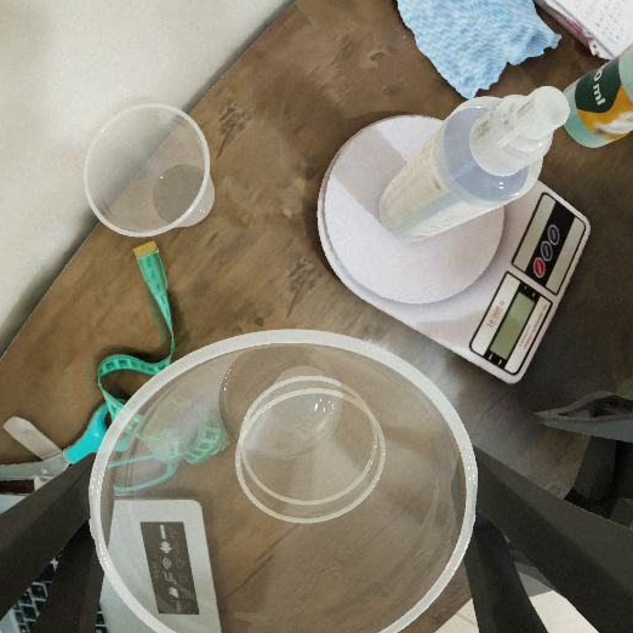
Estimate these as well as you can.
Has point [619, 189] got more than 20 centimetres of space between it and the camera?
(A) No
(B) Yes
B
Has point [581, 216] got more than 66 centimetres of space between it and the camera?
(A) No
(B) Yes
A
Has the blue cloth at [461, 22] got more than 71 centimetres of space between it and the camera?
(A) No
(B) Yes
A
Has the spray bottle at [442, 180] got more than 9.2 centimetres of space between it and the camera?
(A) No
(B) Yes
B
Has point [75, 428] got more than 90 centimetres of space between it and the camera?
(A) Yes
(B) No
B
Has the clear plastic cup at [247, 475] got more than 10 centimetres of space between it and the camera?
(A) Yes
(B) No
A
